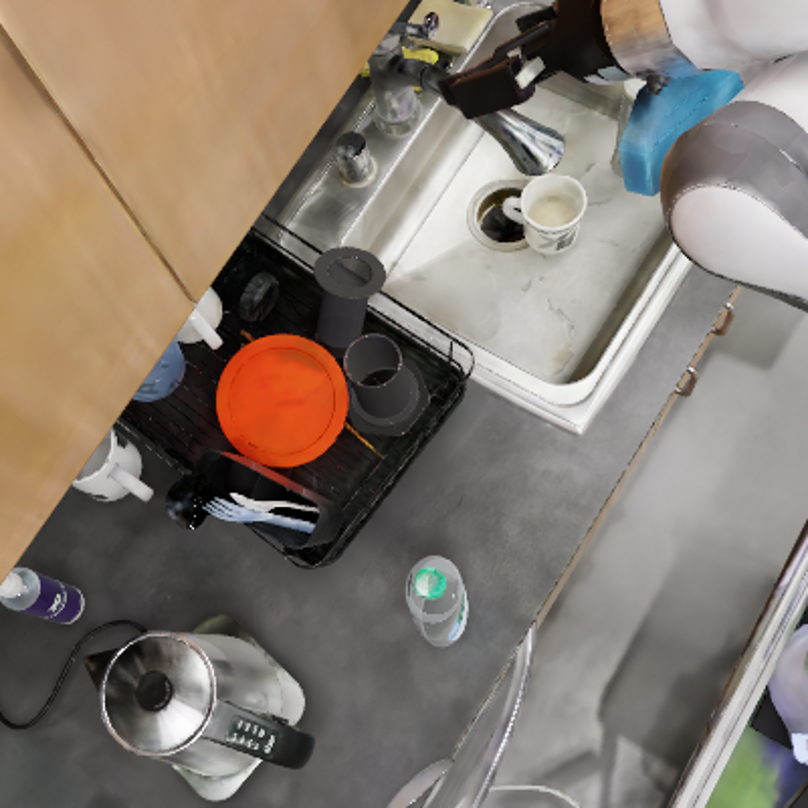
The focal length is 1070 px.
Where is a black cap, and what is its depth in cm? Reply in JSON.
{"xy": [257, 304], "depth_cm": 129.1}
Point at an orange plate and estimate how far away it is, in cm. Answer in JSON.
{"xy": [304, 396], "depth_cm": 125.4}
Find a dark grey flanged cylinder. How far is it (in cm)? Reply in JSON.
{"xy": [344, 328], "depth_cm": 123.7}
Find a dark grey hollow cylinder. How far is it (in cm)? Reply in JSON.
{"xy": [400, 409], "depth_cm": 123.2}
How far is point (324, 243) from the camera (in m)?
1.403
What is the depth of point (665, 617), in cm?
199.6
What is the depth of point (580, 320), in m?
1.437
